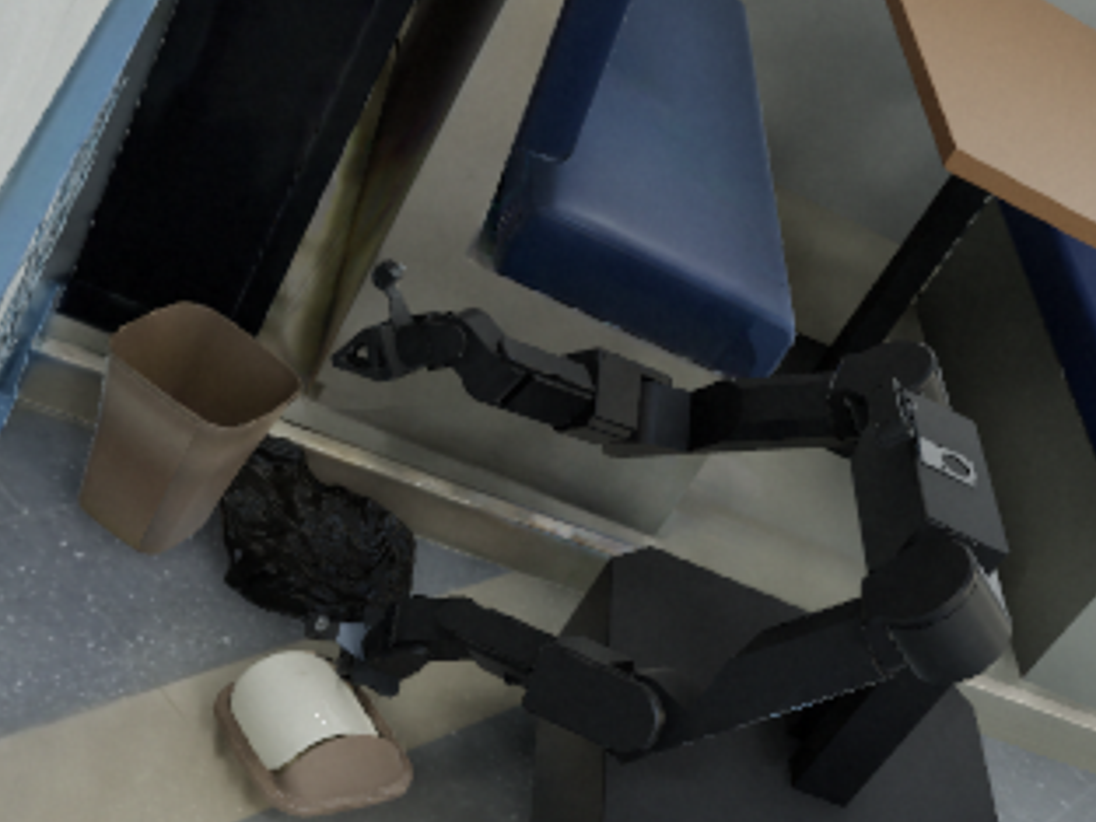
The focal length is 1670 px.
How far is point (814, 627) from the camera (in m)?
1.791
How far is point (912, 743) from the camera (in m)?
2.329
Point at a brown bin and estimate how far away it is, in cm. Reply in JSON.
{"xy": [204, 431], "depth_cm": 200.0}
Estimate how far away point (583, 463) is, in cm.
252.0
